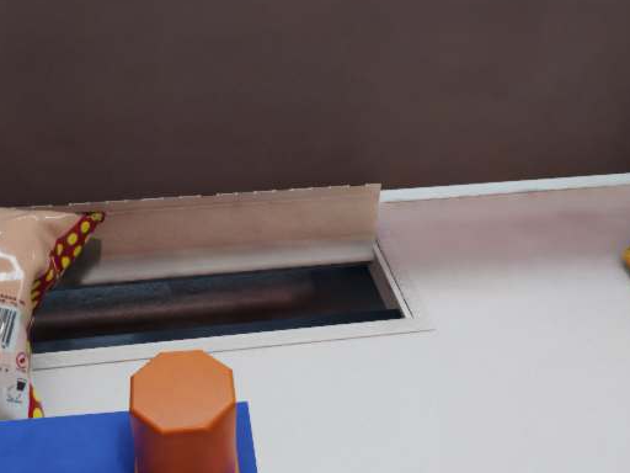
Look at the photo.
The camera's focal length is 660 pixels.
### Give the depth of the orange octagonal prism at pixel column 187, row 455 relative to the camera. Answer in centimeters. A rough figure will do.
12

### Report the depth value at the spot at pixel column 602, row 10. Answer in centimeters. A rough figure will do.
53

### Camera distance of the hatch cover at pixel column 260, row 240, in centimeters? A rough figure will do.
54

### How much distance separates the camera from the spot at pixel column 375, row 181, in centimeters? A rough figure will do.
59

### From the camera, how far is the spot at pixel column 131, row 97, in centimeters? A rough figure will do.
48

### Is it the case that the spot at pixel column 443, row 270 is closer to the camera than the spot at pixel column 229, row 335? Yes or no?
no

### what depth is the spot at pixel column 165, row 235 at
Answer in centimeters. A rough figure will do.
52

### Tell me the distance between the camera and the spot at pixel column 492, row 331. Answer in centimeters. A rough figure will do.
50

